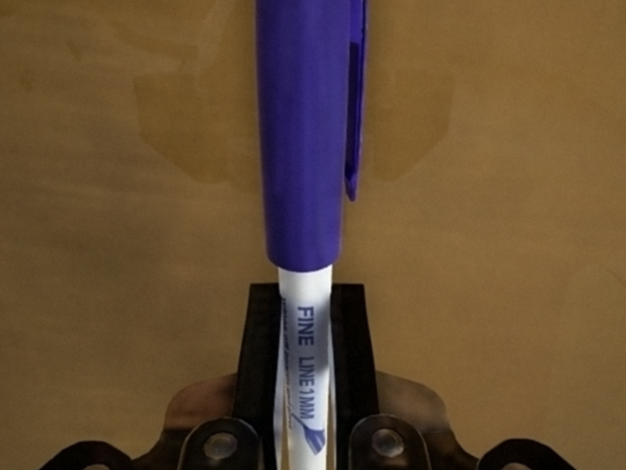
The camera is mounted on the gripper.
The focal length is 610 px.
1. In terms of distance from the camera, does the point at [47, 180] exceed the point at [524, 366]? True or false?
False
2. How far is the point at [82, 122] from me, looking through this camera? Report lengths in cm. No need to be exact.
14 cm
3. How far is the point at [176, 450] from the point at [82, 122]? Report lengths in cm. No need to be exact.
8 cm
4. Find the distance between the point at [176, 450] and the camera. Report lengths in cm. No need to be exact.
10 cm
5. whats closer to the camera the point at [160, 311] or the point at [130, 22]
The point at [130, 22]
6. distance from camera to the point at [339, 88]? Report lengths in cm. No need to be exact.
10 cm
